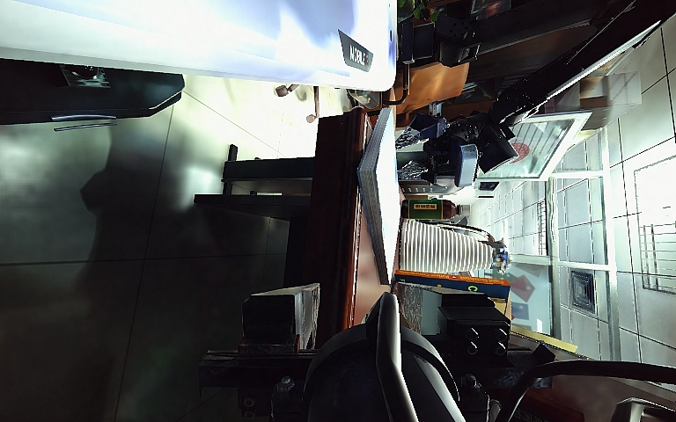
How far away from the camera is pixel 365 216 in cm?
29.1

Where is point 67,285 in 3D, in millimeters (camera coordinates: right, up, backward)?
(-683, -188, -586)

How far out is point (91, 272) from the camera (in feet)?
2.055

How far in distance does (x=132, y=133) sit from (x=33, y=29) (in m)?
0.857

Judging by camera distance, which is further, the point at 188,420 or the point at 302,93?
the point at 302,93

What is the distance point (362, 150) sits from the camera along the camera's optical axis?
0.272 meters

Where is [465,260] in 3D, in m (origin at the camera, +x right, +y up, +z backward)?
(0.318, -0.124, -0.581)

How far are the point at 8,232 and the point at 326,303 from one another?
743mm

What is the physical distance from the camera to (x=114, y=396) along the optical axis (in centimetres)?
68.4

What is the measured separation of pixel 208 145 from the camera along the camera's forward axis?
94.1 centimetres

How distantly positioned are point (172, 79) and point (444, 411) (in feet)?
2.981

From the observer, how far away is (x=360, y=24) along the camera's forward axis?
0.279 metres

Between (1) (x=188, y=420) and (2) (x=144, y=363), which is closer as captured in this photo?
(2) (x=144, y=363)

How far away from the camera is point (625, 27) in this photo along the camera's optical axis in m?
0.383

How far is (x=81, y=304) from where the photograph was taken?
0.611m

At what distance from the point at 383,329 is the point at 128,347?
998 millimetres

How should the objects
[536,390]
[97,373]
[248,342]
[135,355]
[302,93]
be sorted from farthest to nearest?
[302,93] > [135,355] > [97,373] > [536,390] > [248,342]

